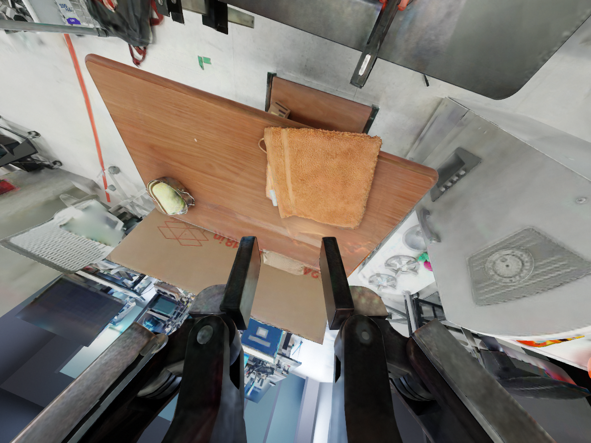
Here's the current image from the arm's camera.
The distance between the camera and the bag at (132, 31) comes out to 80.2cm.
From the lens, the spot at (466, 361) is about 4.6cm away.
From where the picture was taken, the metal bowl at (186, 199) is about 42.8cm away.
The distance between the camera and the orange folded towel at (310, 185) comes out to 31.6cm.
